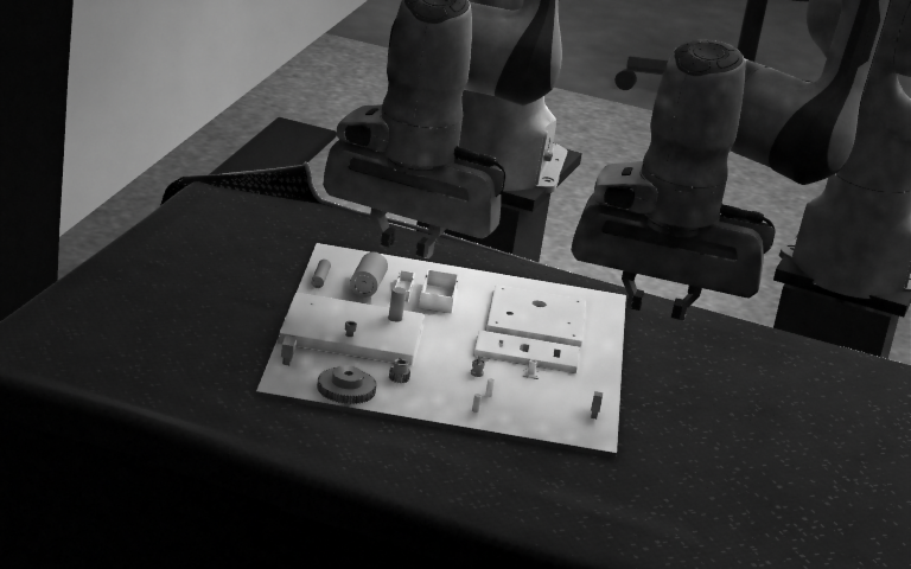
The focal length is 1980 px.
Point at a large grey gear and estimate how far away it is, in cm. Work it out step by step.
Pixel: (333, 383)
Opposite edges: (317, 378), (375, 390)
Span in pixels = √((375 - 317)² + (390 - 378)²) = 59 px
Actual span ≈ 6.3 cm
Depth = focal length × actual span / span in pixels = 1980 × 6.3 / 59 = 211.4 cm
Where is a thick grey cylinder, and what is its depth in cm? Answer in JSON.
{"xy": [364, 273], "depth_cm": 230.0}
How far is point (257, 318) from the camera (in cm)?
224.7
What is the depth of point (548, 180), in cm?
268.3
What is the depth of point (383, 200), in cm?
218.7
